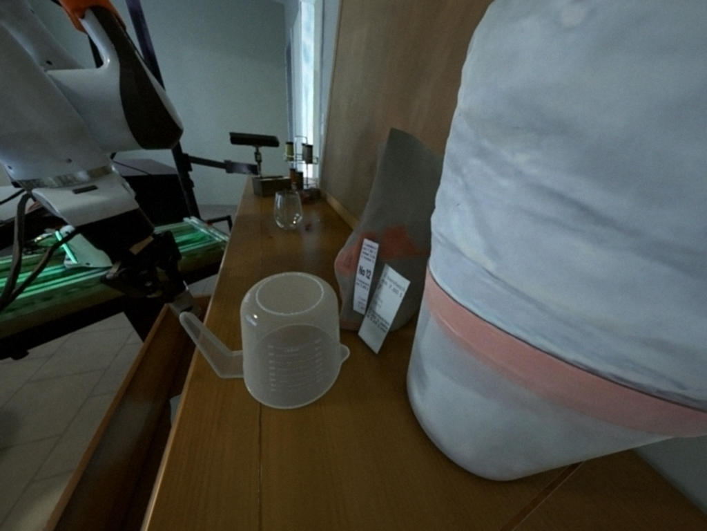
| camera proximity the translucent plastic measuring pitcher located at (284, 341) vs the clear stemless glass located at (291, 209) | translucent plastic measuring pitcher |
| max dimension of the clear stemless glass located at (291, 209) (inches) | 5.0 |
| the clear stemless glass located at (291, 209) width (real) (inches) | 3.3 |
